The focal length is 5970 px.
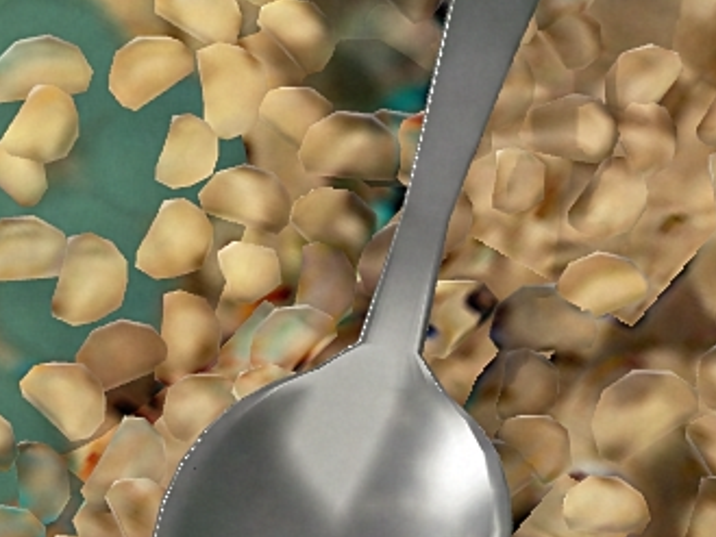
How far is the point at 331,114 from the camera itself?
2.187ft

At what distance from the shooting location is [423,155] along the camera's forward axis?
2.133 feet

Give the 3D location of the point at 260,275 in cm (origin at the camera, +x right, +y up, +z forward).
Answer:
(-1.1, -0.1, 65.1)

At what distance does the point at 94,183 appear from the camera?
666 millimetres

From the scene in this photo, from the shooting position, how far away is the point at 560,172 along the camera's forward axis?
0.67 metres

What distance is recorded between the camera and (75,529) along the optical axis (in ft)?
2.10

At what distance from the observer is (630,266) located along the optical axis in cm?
65.2

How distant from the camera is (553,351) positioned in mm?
652

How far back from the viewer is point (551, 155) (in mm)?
667

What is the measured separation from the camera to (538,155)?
67.0 cm
